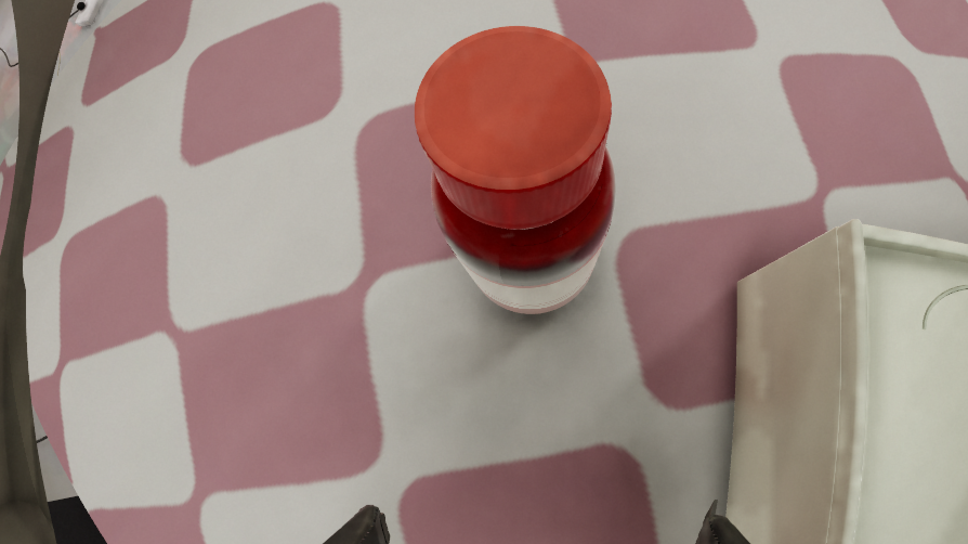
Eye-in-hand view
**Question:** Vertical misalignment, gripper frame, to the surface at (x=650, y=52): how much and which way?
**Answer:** up by 9.5 cm

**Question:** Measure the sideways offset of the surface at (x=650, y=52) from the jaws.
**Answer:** right by 3.6 cm

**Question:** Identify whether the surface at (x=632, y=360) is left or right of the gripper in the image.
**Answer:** right

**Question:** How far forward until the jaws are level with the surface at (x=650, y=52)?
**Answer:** 14.9 cm

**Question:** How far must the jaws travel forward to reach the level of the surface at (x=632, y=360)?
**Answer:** 7.8 cm

